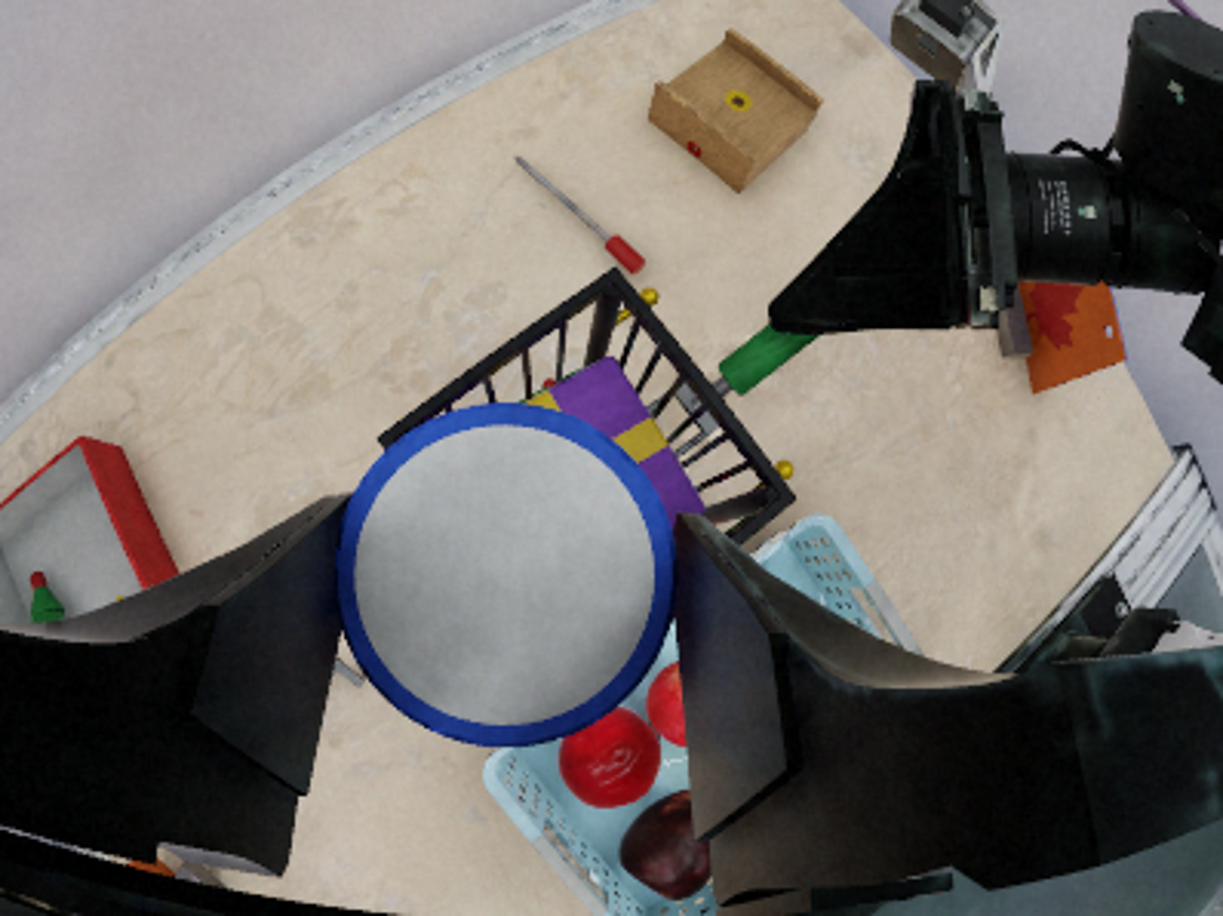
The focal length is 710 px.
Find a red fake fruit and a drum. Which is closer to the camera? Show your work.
Red fake fruit: pixel (606, 776), depth: about 45.3 cm
Drum: pixel (499, 610), depth: about 13.4 cm
Comparison: 13.4 < 45.3
Closer to the camera: drum
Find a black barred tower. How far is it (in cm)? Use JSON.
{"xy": [619, 293], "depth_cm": 22.4}
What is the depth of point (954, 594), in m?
0.53
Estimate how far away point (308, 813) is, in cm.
52.7
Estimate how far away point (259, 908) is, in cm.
6.8
